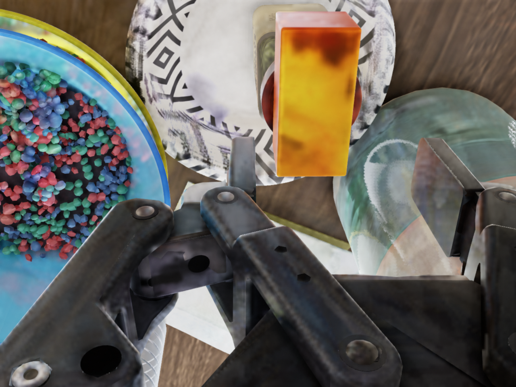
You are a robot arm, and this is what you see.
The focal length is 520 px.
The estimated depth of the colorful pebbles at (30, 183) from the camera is 30.4 cm.
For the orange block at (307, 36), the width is 3.3 cm.
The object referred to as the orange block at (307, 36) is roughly 6.3 cm long.
